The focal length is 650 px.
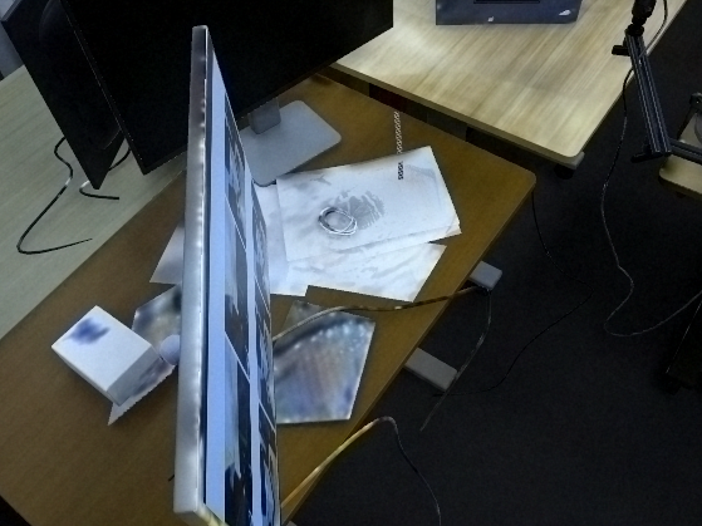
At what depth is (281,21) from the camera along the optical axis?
1140mm

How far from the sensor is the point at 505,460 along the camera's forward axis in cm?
169.2

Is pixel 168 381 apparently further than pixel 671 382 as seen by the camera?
No

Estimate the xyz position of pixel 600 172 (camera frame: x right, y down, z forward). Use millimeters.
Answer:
(857, -310, 2255)

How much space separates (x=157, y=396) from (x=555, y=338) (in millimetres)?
1245

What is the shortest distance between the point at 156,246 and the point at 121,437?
14.78 inches

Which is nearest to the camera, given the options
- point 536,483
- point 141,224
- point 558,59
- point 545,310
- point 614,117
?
point 141,224

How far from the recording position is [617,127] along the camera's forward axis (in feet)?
7.80

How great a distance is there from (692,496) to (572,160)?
958 mm

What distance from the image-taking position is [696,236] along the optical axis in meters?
2.07

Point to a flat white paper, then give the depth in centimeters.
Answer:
(423,201), 124.4 centimeters

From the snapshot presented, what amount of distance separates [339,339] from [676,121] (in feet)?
6.16

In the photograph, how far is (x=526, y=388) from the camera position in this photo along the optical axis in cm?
180.6

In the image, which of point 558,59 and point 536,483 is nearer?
point 558,59

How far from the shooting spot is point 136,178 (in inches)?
51.73

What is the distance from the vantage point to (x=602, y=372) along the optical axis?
1.82 meters

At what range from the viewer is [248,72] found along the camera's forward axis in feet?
3.81

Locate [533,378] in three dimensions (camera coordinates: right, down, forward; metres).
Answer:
(0.509, 0.324, 1.822)
